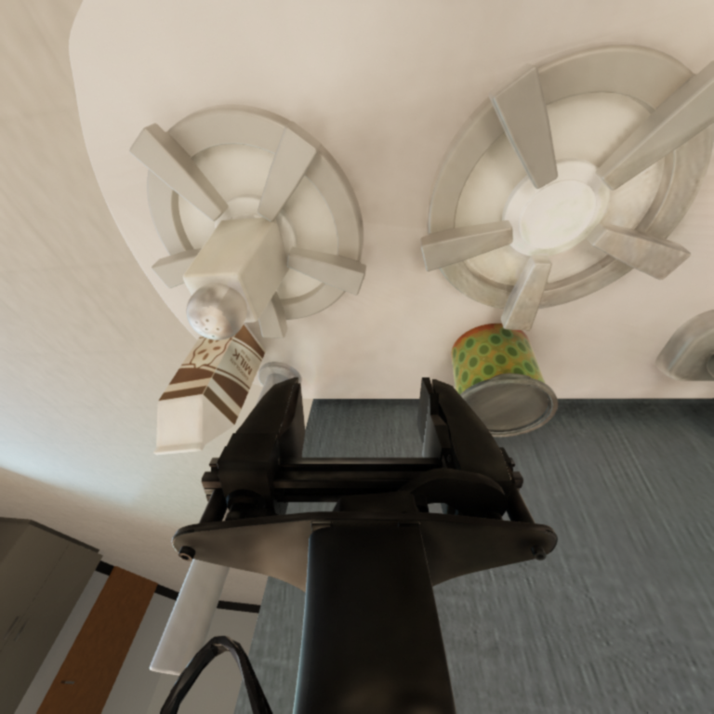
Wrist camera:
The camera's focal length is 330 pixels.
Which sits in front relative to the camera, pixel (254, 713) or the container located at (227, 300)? pixel (254, 713)
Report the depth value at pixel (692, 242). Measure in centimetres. 18.9 centimetres
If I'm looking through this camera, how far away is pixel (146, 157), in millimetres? 166 millimetres
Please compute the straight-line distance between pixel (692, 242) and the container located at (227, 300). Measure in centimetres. 25.5 centimetres
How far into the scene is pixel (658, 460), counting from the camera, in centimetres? 24.9 centimetres
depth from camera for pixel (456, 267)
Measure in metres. 0.207 metres
